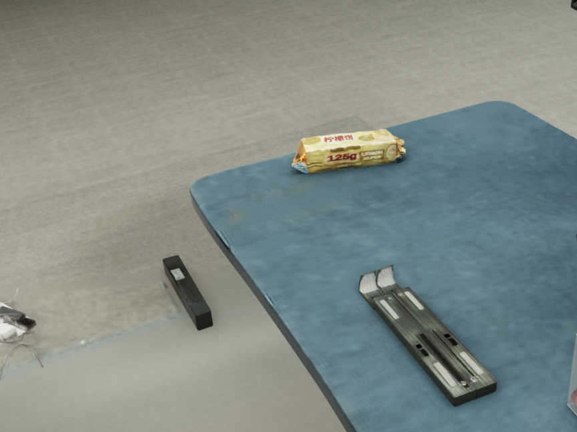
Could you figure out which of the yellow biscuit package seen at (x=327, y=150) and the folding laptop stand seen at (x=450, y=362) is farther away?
the yellow biscuit package
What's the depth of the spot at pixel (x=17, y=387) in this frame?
2.23 meters
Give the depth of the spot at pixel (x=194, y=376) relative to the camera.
2.21 meters
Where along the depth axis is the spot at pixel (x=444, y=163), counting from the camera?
1.51 meters
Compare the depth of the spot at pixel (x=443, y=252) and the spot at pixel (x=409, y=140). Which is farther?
the spot at pixel (x=409, y=140)
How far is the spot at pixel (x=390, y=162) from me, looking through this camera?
1.52 meters
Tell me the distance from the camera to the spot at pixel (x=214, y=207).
1.44 meters
